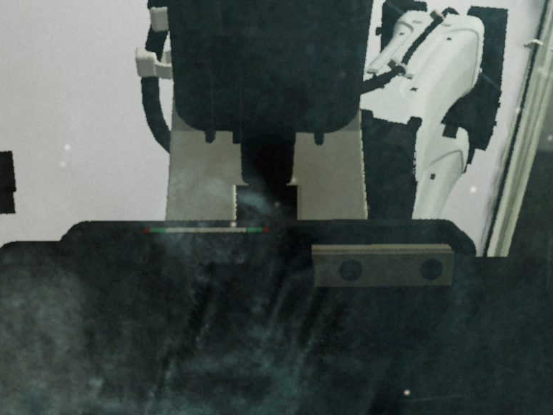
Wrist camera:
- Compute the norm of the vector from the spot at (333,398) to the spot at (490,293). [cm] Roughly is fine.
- 2 cm
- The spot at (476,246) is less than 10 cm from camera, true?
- Yes
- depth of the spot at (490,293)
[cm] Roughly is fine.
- 6 cm
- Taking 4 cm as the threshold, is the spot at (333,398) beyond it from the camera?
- Yes
